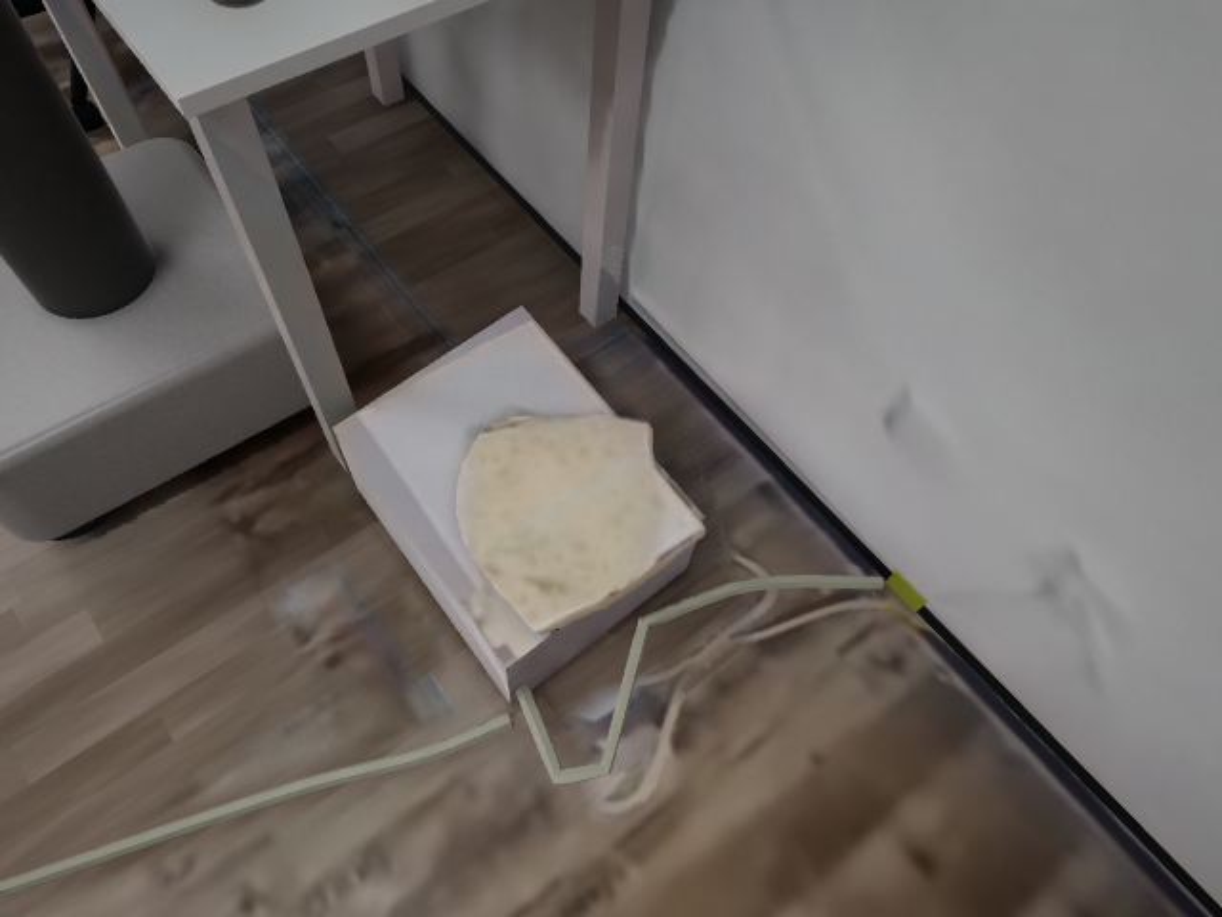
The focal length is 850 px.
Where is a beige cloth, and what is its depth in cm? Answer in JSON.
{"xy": [562, 530], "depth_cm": 110.9}
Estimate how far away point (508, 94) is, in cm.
151.8
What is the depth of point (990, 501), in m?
1.075
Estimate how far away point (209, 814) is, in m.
1.118
